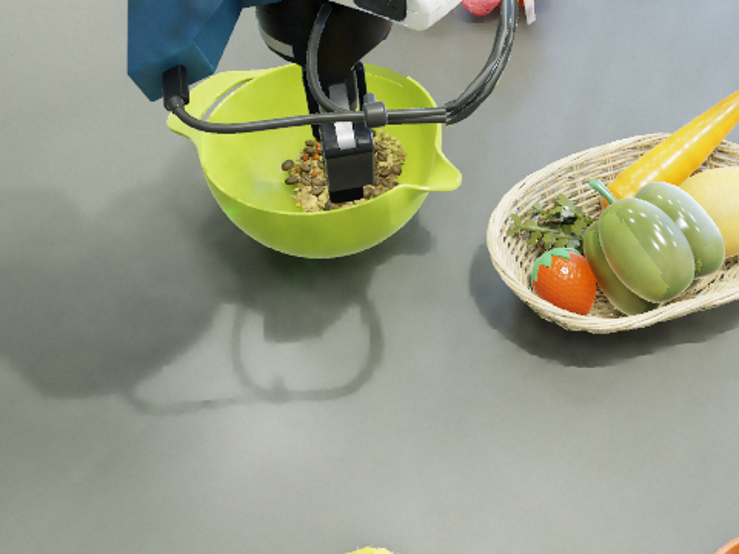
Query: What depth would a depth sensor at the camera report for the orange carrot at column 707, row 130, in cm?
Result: 71.7 cm
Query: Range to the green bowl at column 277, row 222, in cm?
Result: 67.9 cm
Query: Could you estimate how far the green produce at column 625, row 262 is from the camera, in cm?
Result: 65.0 cm
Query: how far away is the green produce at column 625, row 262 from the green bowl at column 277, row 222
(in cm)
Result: 23.9 cm
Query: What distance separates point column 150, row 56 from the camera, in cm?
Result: 44.6 cm
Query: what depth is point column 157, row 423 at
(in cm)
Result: 67.7 cm
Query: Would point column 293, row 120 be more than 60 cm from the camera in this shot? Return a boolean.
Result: false
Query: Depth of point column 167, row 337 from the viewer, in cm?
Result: 72.9 cm
